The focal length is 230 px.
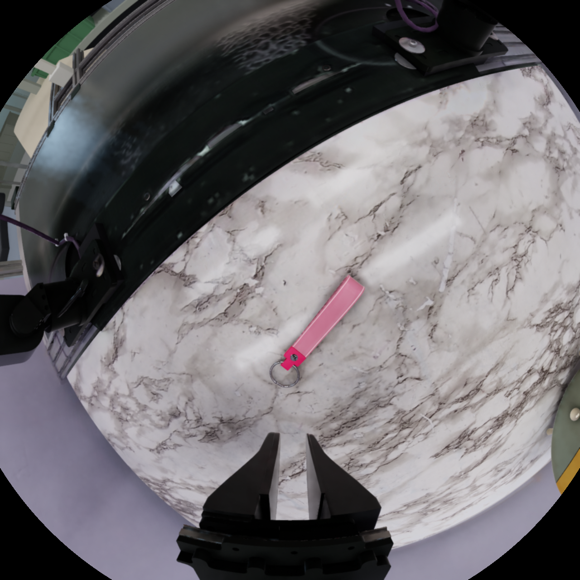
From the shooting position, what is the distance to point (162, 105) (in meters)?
0.200

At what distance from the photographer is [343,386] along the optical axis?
8.37 inches

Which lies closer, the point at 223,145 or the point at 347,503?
the point at 347,503

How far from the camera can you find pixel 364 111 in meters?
0.170

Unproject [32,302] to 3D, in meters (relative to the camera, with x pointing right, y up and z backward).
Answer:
(-0.279, -0.013, -0.142)

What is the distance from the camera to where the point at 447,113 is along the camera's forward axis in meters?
0.155

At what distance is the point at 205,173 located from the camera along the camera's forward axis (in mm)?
204

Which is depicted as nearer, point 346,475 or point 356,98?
point 346,475

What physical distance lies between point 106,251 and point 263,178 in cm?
21.2

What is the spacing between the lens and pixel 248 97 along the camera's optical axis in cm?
18.5

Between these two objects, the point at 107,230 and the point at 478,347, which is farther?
the point at 107,230

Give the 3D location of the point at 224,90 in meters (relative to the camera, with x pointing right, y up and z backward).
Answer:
(-0.072, 0.221, -0.187)

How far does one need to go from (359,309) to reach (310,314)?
4.3cm

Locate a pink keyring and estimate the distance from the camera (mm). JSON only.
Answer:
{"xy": [333, 313], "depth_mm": 190}

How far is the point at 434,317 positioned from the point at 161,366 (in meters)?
0.307

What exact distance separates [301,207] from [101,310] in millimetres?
299

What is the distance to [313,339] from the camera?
0.203m

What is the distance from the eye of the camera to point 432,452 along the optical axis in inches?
8.14
